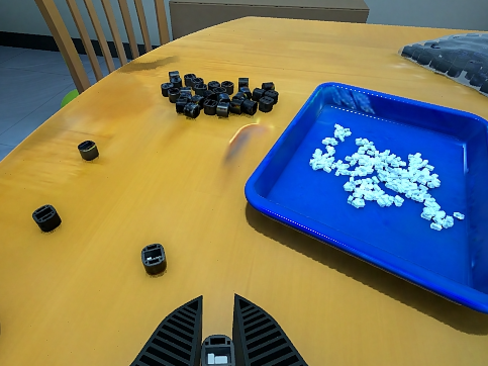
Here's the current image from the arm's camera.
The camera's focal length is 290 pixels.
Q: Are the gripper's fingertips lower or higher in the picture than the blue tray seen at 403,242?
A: Lower.
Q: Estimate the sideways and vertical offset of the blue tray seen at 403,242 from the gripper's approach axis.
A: Right 0.131 m; down 0.012 m.
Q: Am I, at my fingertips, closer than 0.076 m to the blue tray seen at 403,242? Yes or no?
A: No.
